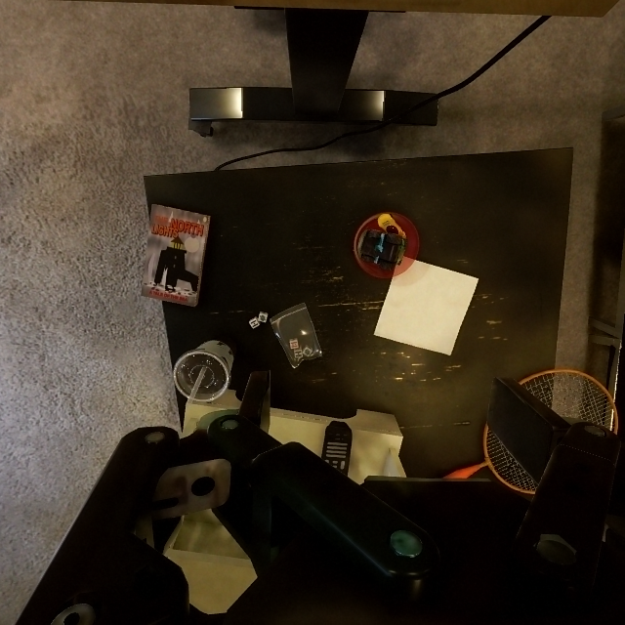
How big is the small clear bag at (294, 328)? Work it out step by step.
Physical size ~ 10.9 cm
Endpoints: (286, 310), (308, 359)
Size in pixels = sqrt((308 - 286)**2 + (359 - 310)**2) = 54 px
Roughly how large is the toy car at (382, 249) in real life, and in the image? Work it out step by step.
Physical size ~ 8.6 cm
Endpoints: (358, 244), (403, 255)
Size in pixels = sqrt((403 - 358)**2 + (255 - 244)**2) = 46 px
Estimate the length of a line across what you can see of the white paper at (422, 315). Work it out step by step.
Physical size ~ 16.6 cm
Endpoints: (413, 345), (438, 266)
Size in pixels = sqrt((438 - 413)**2 + (345 - 266)**2) = 83 px
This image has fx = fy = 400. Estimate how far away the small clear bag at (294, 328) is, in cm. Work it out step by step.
Depth = focal length * physical size / size in pixels = 400 * 10.9 / 54 = 80.7 cm
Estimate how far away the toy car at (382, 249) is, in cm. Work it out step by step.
Depth = focal length * physical size / size in pixels = 400 * 8.6 / 46 = 74.8 cm
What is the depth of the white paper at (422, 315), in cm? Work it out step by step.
Depth = focal length * physical size / size in pixels = 400 * 16.6 / 83 = 80.0 cm
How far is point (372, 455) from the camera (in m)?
0.777
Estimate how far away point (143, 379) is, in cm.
123.9
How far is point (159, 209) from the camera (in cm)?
73.2
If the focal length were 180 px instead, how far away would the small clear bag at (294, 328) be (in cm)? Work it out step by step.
Depth = focal length * physical size / size in pixels = 180 * 10.9 / 54 = 36.3 cm
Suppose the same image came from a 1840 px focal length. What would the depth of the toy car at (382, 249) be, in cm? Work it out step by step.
Depth = focal length * physical size / size in pixels = 1840 * 8.6 / 46 = 344.0 cm
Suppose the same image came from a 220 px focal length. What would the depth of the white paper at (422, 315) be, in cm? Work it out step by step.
Depth = focal length * physical size / size in pixels = 220 * 16.6 / 83 = 44.0 cm
